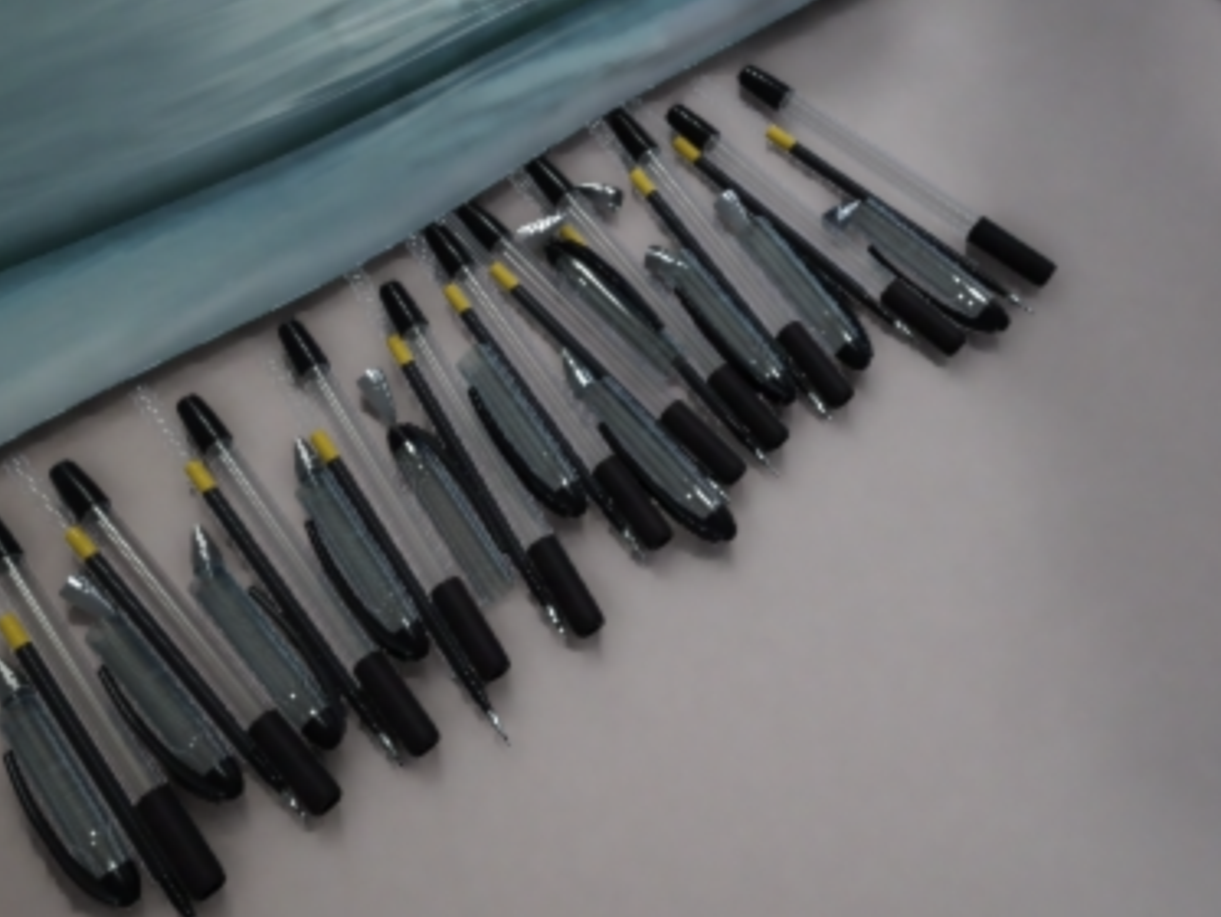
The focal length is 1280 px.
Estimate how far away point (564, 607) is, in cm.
34.7
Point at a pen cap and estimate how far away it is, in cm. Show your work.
Location: (93, 866)
Edges: (3, 707), (124, 910)
Size in pixels = √((124 - 3)² + (910 - 707)²) = 236 px
Real size ≈ 6.0 cm
Depth = focal length × real size / size in pixels = 1280 × 6.0 / 236 = 32.5 cm
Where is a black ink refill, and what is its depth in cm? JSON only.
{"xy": [237, 731], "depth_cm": 33.0}
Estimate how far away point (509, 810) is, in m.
0.33
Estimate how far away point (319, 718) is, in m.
0.33
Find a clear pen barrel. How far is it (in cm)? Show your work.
Location: (931, 201)
Edges: (740, 71), (1050, 278)
Size in pixels = √((1050 - 740)² + (278 - 71)²) = 373 px
Real size ≈ 12.5 cm
Depth = focal length × real size / size in pixels = 1280 × 12.5 / 373 = 42.9 cm
